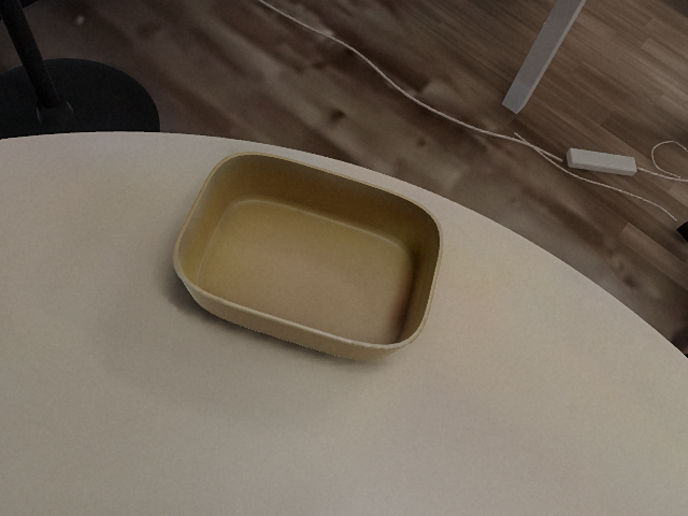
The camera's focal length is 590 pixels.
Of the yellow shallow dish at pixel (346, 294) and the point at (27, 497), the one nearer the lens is the point at (27, 497).
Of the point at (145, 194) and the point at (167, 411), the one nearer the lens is the point at (167, 411).
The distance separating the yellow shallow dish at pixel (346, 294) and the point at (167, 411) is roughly 143 mm.
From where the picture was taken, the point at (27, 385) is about 365 mm away.
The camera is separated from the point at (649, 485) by 391 mm.
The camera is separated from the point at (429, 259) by 415 mm.
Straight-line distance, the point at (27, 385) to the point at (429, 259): 272 mm.
